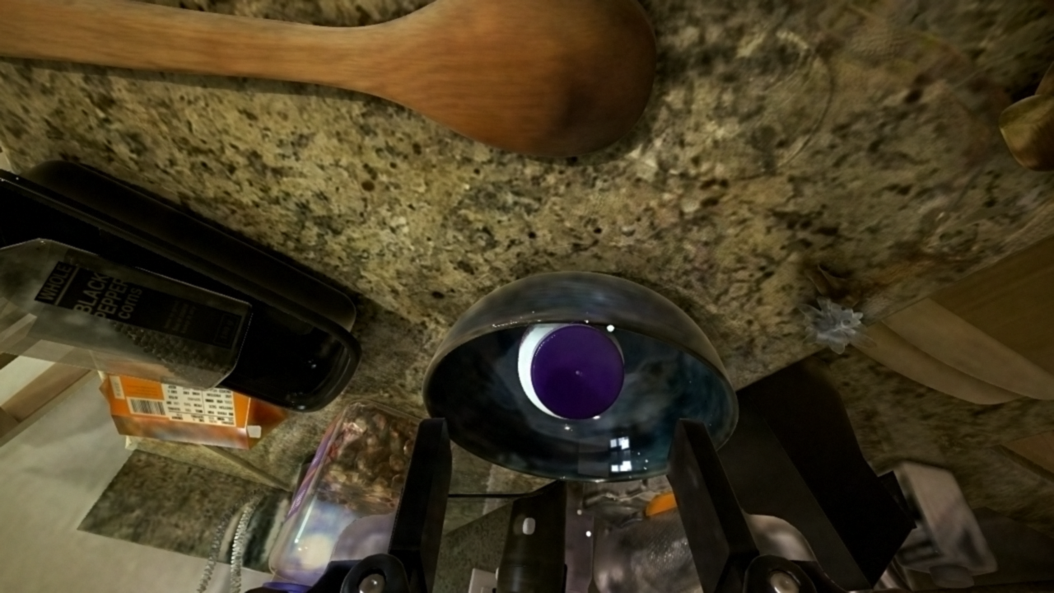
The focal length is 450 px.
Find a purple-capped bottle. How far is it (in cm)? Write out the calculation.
Pixel: (561, 371)
Endpoints: (571, 322), (571, 419)
Size in pixels = 419 - 322 = 97 px
Physical size ≈ 4.0 cm
Distance = focal length × physical size / size in pixels = 450 × 4.0 / 97 = 18.6 cm
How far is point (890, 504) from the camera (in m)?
0.386
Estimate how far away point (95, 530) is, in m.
0.577
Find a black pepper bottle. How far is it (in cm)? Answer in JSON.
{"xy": [81, 330], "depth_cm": 25.5}
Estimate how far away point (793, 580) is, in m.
0.083
